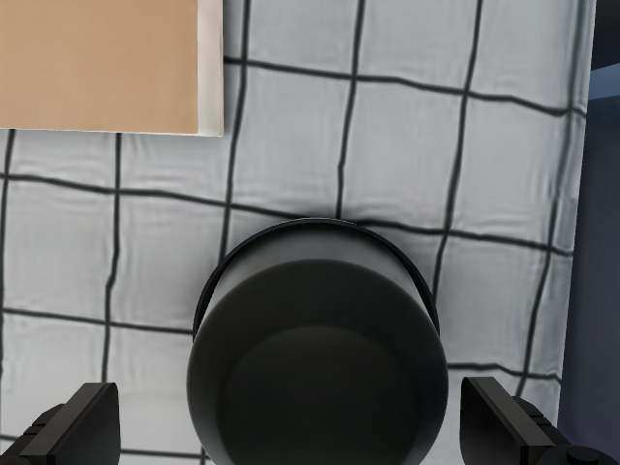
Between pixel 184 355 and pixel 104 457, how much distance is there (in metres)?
0.076

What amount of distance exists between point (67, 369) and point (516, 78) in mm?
187

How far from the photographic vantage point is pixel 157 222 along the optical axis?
199 millimetres

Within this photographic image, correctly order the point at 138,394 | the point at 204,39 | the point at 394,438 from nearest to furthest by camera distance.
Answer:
the point at 394,438 < the point at 204,39 < the point at 138,394

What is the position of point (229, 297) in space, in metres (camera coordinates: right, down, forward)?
(-0.020, 0.016, 0.145)

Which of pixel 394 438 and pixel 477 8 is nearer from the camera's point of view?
pixel 394 438

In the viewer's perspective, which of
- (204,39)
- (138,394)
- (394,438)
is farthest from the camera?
(138,394)

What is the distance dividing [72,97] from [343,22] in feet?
0.300

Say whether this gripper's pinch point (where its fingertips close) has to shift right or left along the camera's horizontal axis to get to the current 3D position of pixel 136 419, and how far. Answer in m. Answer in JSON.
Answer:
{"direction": "left", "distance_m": 0.059}

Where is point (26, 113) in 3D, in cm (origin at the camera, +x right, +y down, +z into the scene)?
(-9.1, -3.8, 18.5)

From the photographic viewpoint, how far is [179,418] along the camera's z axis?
0.210m

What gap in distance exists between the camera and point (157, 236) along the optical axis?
200mm

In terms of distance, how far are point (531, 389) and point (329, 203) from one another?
10.0 centimetres

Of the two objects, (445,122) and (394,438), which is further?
(445,122)

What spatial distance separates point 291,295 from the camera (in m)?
0.137

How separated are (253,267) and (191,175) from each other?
5.8cm

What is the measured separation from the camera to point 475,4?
0.188 metres

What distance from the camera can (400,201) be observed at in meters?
0.198

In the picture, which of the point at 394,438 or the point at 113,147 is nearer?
the point at 394,438

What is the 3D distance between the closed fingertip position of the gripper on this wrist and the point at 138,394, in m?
0.084

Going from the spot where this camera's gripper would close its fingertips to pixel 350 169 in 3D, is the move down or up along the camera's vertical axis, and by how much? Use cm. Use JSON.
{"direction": "up", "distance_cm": 6.7}

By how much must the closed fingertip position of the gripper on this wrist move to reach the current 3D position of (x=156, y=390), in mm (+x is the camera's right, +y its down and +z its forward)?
(-51, 13, 59)

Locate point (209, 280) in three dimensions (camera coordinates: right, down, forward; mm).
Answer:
(-32, 15, 184)

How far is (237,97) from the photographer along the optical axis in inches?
7.60

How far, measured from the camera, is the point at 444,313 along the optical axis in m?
0.204

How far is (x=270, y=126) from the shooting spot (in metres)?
0.195

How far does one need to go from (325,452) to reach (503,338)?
0.316 feet
